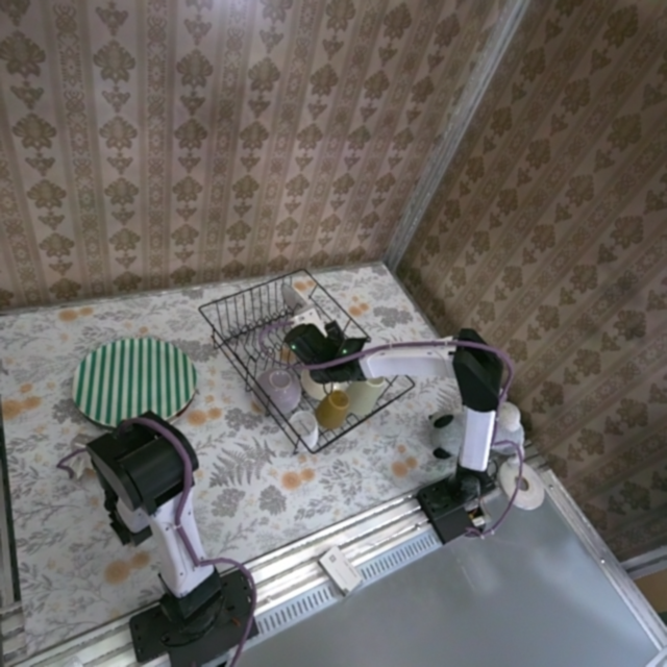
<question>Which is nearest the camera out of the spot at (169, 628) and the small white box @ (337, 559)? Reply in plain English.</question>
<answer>Between the spot at (169, 628) and the small white box @ (337, 559), the one that comes first in depth is the spot at (169, 628).</answer>
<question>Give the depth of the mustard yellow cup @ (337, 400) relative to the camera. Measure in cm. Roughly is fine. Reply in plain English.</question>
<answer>From where the picture was taken, the mustard yellow cup @ (337, 400) is about 106 centimeters away.</answer>
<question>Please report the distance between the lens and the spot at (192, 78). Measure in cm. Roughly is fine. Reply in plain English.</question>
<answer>The distance between the lens and the spot at (192, 78) is 91 centimeters.</answer>
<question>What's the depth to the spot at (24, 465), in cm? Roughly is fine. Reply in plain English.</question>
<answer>The distance between the lens and the spot at (24, 465) is 90 centimeters.</answer>
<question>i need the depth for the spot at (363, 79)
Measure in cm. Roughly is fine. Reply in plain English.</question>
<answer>Along the camera's viewing axis, the spot at (363, 79) is 107 centimeters out.</answer>
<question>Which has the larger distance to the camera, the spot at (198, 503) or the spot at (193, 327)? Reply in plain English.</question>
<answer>Measured from the camera, the farther of the spot at (198, 503) and the spot at (193, 327) is the spot at (193, 327).</answer>
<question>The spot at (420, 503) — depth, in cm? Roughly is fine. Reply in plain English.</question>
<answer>The distance from the camera to the spot at (420, 503) is 107 centimeters.</answer>
